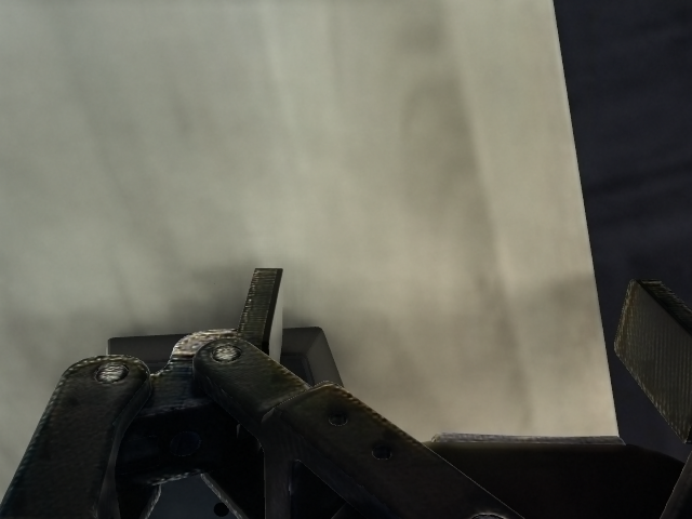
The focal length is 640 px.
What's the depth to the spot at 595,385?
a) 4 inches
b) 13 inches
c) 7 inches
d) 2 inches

c

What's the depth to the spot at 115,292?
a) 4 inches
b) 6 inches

b

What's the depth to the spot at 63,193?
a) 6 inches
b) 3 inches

a

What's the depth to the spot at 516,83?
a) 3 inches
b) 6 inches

b

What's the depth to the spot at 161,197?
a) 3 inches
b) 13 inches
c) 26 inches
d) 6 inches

d

